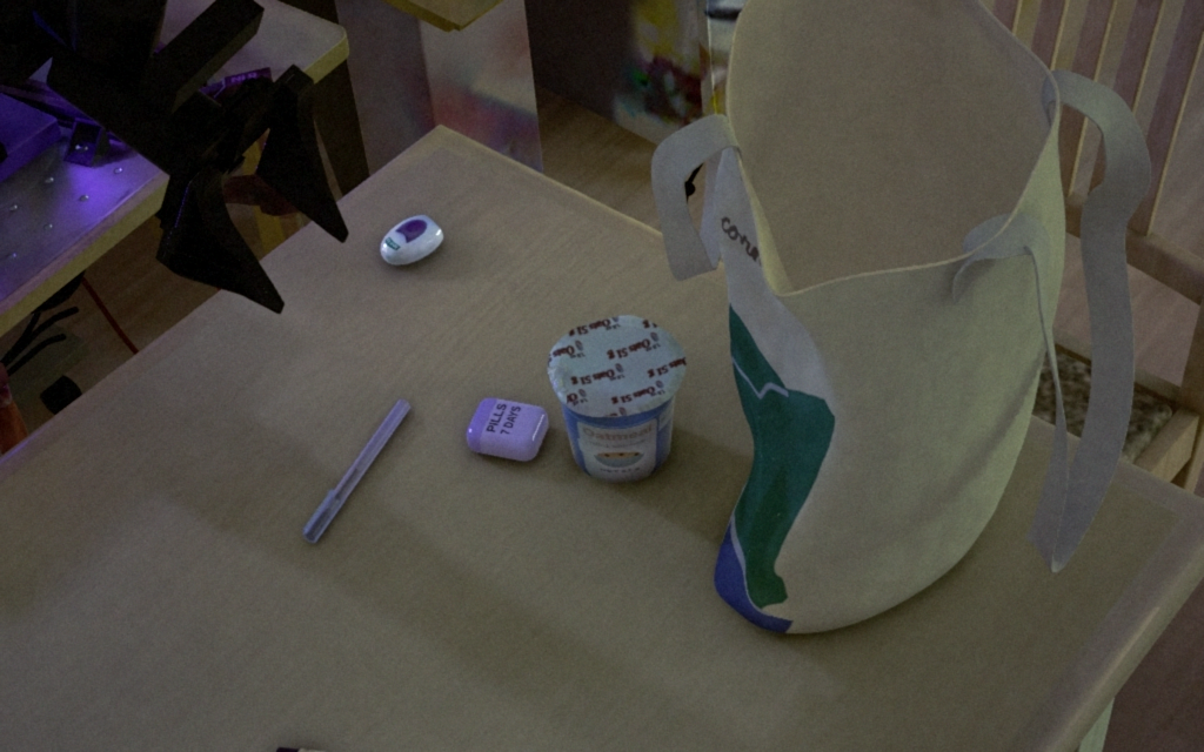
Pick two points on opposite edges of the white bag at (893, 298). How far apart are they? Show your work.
Real span ≈ 25.0 cm
Opposite edges: (729, 324), (1126, 262)
Apparent span = √((1126 - 729)² + (324 - 262)²) = 402 px
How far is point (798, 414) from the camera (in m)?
1.142
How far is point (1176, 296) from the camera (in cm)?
251.6
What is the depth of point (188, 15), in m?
1.707
